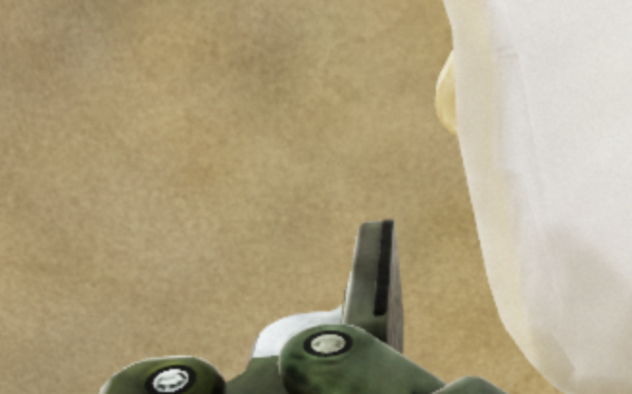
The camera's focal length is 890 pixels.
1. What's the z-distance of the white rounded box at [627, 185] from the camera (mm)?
220
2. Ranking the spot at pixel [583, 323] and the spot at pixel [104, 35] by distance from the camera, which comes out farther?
spot at pixel [104, 35]
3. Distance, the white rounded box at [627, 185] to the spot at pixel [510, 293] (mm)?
45
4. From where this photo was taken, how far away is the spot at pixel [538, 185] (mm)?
224
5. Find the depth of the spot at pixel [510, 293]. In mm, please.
242
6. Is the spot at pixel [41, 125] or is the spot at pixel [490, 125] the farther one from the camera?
spot at pixel [41, 125]
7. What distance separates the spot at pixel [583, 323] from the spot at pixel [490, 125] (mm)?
62
